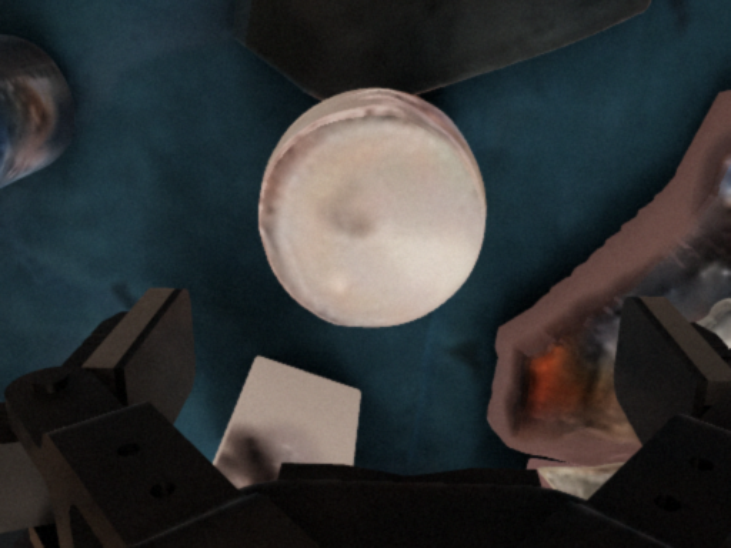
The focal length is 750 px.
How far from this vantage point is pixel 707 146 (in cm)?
27.6

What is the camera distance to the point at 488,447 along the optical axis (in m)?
0.336

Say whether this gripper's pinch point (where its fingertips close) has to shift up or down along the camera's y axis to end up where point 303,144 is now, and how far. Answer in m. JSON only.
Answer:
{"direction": "up", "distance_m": 0.046}

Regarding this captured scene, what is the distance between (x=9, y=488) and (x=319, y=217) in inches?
4.97

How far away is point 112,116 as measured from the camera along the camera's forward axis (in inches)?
11.46

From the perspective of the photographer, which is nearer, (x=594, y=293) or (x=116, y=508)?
(x=116, y=508)

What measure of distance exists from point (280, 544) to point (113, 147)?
0.260 m

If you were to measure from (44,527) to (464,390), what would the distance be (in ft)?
0.782

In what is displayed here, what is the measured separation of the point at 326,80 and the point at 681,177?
0.461 ft

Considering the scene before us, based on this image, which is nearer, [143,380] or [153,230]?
[143,380]

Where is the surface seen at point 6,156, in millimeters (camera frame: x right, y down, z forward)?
(-115, -38, 239)

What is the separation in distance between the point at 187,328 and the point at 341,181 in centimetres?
7.9

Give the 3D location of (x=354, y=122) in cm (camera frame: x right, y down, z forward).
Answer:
(-0.3, -4.2, 20.5)

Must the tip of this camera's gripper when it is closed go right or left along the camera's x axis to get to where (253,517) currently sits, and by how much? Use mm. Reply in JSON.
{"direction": "left", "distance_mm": 18}

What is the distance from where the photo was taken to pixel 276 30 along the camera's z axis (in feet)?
0.805

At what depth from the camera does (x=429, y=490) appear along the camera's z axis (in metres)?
0.085

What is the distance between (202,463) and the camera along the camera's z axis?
7.9 centimetres

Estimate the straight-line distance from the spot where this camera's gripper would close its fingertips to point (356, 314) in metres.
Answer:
0.070

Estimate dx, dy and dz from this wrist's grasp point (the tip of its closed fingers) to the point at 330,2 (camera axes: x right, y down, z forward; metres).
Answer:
(-0.019, -0.095, 0.076)

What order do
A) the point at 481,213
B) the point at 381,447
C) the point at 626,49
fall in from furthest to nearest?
the point at 381,447 > the point at 626,49 > the point at 481,213

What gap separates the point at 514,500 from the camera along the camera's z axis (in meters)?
0.083

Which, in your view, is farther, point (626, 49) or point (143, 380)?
point (626, 49)

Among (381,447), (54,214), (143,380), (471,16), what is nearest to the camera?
(143,380)

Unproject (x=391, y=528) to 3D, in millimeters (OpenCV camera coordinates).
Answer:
(3, 27, 78)

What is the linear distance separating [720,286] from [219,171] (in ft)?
0.631

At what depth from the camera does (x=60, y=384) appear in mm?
104

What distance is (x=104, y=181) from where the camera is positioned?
0.300 meters
